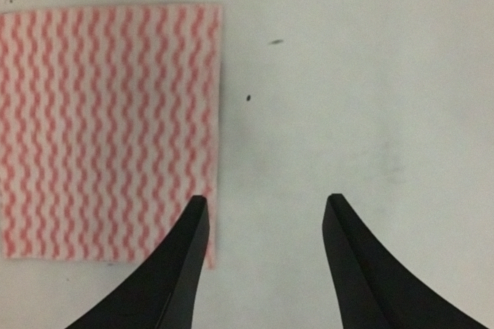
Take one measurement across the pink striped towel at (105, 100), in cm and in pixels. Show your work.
Actual size ≈ 23.2 cm
Edges: (100, 260), (108, 5)
Size in the image = √((108 − 100)² + (260 − 5)²) = 255 px
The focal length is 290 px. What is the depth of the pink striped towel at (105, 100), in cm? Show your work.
Depth = focal length × actual size ÷ size in the image = 290 × 23.2 ÷ 255 = 26.4 cm
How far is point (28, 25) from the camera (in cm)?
26.8
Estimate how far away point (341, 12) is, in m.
0.23
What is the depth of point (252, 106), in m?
0.25
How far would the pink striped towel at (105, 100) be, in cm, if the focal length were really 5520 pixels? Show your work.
Depth = focal length × actual size ÷ size in the image = 5520 × 23.2 ÷ 255 = 502.2 cm
